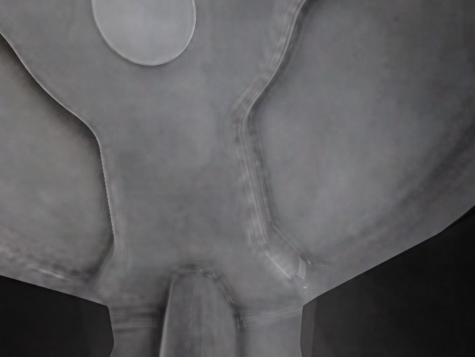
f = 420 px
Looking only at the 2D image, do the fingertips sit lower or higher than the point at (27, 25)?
lower
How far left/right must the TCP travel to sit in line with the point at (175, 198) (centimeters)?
1.2 cm to the left
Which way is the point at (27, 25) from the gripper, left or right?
left
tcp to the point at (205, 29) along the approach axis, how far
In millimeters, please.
approximately 32 mm
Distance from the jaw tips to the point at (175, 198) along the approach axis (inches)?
approximately 1.6 in
